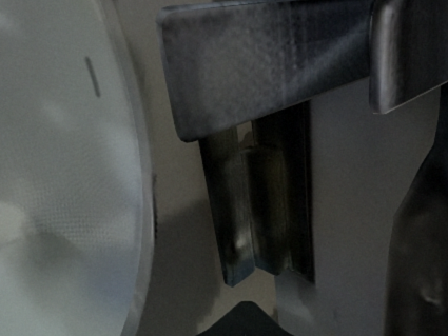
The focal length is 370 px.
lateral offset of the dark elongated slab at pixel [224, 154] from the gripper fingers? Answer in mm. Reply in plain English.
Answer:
Relative to the jaws, the side-to-side position of the dark elongated slab at pixel [224, 154] is 17 millimetres to the left.
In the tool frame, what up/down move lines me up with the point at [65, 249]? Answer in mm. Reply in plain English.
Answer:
The up/down move of the end effector in its own frame that lines it up with the point at [65, 249] is 51 millimetres down.
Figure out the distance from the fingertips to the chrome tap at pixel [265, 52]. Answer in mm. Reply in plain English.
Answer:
From the end effector fingertips to the chrome tap at pixel [265, 52] it is 78 millimetres.
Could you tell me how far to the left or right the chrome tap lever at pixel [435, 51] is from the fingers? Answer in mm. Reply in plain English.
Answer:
Compared with the fingertips, the chrome tap lever at pixel [435, 51] sits off to the side by 56 millimetres to the right.
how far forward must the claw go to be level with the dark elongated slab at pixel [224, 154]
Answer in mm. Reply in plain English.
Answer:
Only counting the approach direction, the dark elongated slab at pixel [224, 154] is forward of the fingertip plane by 168 millimetres.
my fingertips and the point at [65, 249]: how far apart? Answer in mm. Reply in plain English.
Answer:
The distance from the fingertips to the point at [65, 249] is 231 millimetres.
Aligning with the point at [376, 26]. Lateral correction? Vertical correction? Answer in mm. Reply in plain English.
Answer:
In the plane normal to the approach direction, the tool must move to align with the point at [376, 26] by 30 millimetres to the right and 74 millimetres up.
